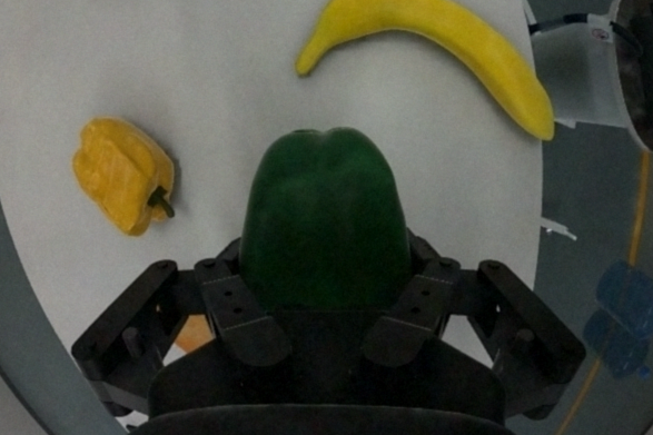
The estimated depth of the yellow banana at [476, 39] from the camera is 162 mm.
The left-right offset of the yellow pepper at [146, 185] with respect to the end effector is 115 mm to the left.
The arm's lateral step to align the jaws with the yellow banana at [476, 39] is 93 mm to the right.
